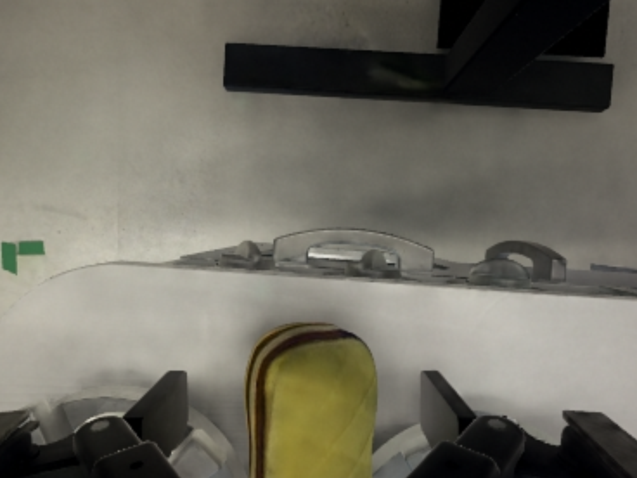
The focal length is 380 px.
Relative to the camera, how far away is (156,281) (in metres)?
0.181

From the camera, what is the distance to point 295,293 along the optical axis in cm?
18.0

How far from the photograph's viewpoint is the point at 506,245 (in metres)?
0.374

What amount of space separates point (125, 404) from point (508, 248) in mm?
342

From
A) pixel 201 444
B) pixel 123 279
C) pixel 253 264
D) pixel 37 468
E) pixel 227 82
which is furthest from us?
pixel 227 82

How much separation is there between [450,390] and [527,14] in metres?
0.397

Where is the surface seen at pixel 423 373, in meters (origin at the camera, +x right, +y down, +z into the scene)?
(0.038, 0.049, 0.138)

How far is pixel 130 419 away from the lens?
0.104 meters

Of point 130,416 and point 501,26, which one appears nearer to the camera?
point 130,416

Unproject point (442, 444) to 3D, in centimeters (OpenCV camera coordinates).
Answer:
(2.6, 4.4, 8.2)

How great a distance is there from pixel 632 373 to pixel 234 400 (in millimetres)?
188

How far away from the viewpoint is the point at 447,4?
1.880ft

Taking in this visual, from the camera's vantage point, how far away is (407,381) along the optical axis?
181 millimetres

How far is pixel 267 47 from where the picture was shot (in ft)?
1.925

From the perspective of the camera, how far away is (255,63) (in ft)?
1.929

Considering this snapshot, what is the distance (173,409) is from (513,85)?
64.2cm

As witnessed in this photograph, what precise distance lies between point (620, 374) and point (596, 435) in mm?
124

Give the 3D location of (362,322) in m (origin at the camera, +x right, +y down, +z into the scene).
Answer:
(0.021, 0.040, 0.180)

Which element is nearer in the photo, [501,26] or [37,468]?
[37,468]

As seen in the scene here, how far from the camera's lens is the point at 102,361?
0.183m

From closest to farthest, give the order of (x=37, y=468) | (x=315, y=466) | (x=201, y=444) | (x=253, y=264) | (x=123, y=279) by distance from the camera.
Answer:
(x=37, y=468) → (x=315, y=466) → (x=201, y=444) → (x=123, y=279) → (x=253, y=264)

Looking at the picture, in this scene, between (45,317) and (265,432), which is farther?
(45,317)

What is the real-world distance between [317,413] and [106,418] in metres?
0.065
